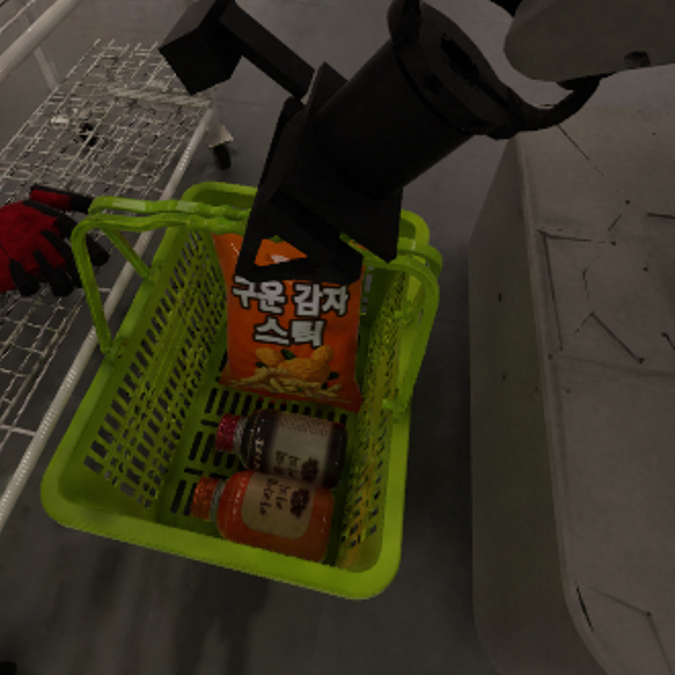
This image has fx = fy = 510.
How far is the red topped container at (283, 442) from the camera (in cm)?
50.5
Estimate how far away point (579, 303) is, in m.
0.39
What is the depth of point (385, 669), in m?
0.45
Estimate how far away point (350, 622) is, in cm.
46.8
